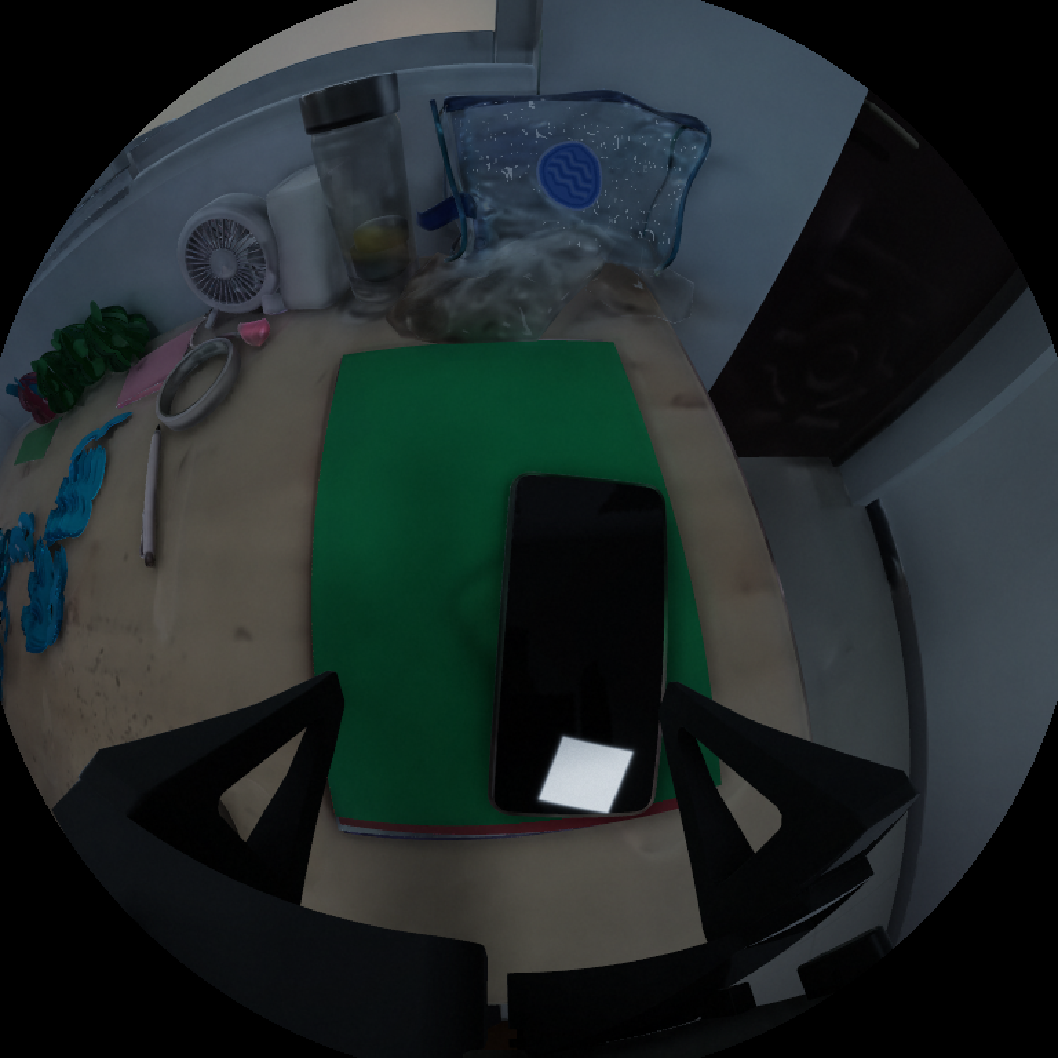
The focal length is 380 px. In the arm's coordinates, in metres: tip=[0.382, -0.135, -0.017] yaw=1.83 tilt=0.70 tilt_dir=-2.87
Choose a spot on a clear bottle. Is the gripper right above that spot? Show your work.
Clear bottle: pixel (375, 256)
Where the gripper would land: (504, 691)
Error right in the image ≈ -0.109 m
Error up in the image ≈ 0.280 m
Image right, in the arm's axes = (cos(yaw), sin(yaw)) = (cos(1.83), sin(1.83)) = (-0.256, 0.967)
Image up, in the arm's axes = (-sin(yaw), cos(yaw)) = (-0.967, -0.256)
Move = error right × image right + error up × image up = -0.109 × (-0.256, 0.967) + 0.280 × (-0.967, -0.256) = (-0.243, -0.177) m
New position = tip + move = (0.382, -0.135) + (-0.243, -0.177) = (0.139, -0.312) m
Distance to move = √((-0.243)² + (-0.177)²) = 0.301 m
Lined up (within 0.02 m)? 0.301 ≥ 0.02, so no
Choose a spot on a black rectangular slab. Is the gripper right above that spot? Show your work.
Black rectangular slab: pixel (568, 559)
Where the gripper would land: (504, 691)
Error right in the image ≈ 0.028 m
Error up in the image ≈ 0.060 m
Image right, in the arm's axes = (cos(yaw), sin(yaw)) = (cos(1.83), sin(1.83)) = (-0.256, 0.967)
Image up, in the arm's axes = (-sin(yaw), cos(yaw)) = (-0.967, -0.256)
Move = error right × image right + error up × image up = 0.028 × (-0.256, 0.967) + 0.060 × (-0.967, -0.256) = (-0.065, 0.012) m
New position = tip + move = (0.382, -0.135) + (-0.065, 0.012) = (0.317, -0.123) m
Distance to move = √((-0.065)² + 0.012²) = 0.066 m
Lined up (within 0.02 m)? 0.066 ≥ 0.02, so no
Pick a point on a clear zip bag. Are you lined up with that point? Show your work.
Clear zip bag: pixel (514, 163)
Where the gripper would land: (504, 691)
Error right in the image ≈ -0.006 m (measured parallel to the ground, though from here the point appears right of the landing spot)
Error up in the image ≈ 0.292 m
Image right, in the arm's axes = (cos(yaw), sin(yaw)) = (cos(1.83), sin(1.83)) = (-0.256, 0.967)
Image up, in the arm's axes = (-sin(yaw), cos(yaw)) = (-0.967, -0.256)
Move = error right × image right + error up × image up = -0.006 × (-0.256, 0.967) + 0.292 × (-0.967, -0.256) = (-0.281, -0.081) m
New position = tip + move = (0.382, -0.135) + (-0.281, -0.081) = (0.101, -0.216) m
Distance to move = √((-0.281)² + (-0.081)²) = 0.292 m
Lined up (within 0.02 m)? 0.292 ≥ 0.02, so no
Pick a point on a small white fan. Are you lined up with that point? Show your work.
Small white fan: pixel (222, 267)
Where the gripper would land: (504, 691)
Error right in the image ≈ -0.276 m
Error up in the image ≈ 0.307 m
Image right, in the arm's axes = (cos(yaw), sin(yaw)) = (cos(1.83), sin(1.83)) = (-0.256, 0.967)
Image up, in the arm's axes = (-sin(yaw), cos(yaw)) = (-0.967, -0.256)
Move = error right × image right + error up × image up = -0.276 × (-0.256, 0.967) + 0.307 × (-0.967, -0.256) = (-0.226, -0.345) m
New position = tip + move = (0.382, -0.135) + (-0.226, -0.345) = (0.156, -0.480) m
Distance to move = √((-0.226)² + (-0.345)²) = 0.412 m
Lined up (within 0.02 m)? 0.412 ≥ 0.02, so no
